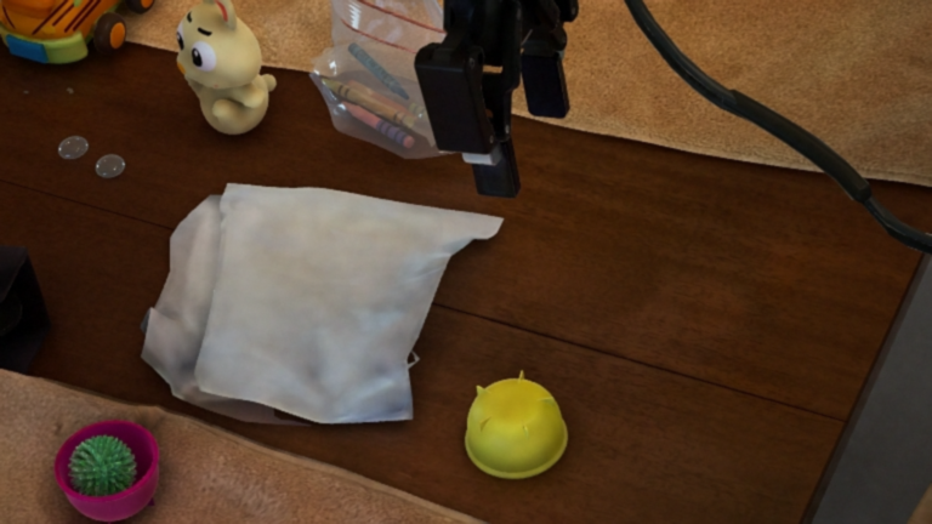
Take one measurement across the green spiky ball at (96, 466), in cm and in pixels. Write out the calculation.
Actual size ≈ 3.7 cm
Edges: (69, 472), (132, 459)
Size in pixels = √((132 − 69)² + (472 − 459)²) = 64 px
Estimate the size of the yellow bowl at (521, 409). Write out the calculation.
Actual size ≈ 6.0 cm
Edges: (465, 445), (560, 411)
Size in pixels = √((560 − 465)² + (445 − 411)²) = 101 px
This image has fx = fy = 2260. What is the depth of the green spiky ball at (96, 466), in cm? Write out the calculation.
Distance = focal length × actual size ÷ size in pixels = 2260 × 3.7 ÷ 64 = 130.7 cm
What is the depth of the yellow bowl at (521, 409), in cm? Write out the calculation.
Distance = focal length × actual size ÷ size in pixels = 2260 × 6.0 ÷ 101 = 134.3 cm
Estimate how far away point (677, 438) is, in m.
1.313
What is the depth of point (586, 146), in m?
1.493
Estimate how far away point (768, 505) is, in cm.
127.3
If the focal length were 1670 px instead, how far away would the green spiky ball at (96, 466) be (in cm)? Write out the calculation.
Distance = focal length × actual size ÷ size in pixels = 1670 × 3.7 ÷ 64 = 96.5 cm
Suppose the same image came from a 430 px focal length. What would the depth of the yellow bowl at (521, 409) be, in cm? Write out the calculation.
Distance = focal length × actual size ÷ size in pixels = 430 × 6.0 ÷ 101 = 25.5 cm
